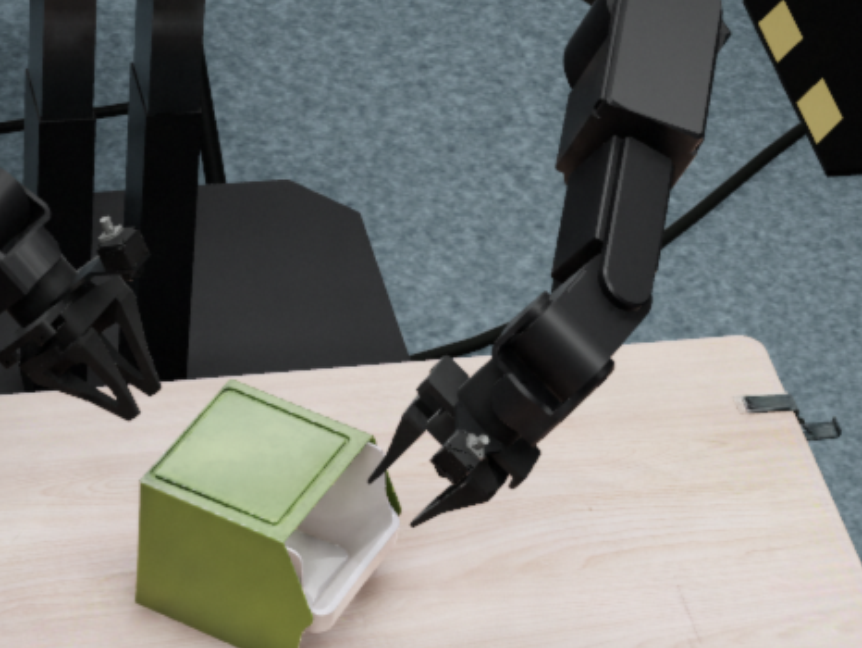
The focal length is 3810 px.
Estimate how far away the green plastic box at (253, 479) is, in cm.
285.4
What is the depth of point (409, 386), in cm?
310.1
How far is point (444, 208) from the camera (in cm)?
427.7
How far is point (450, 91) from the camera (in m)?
4.44
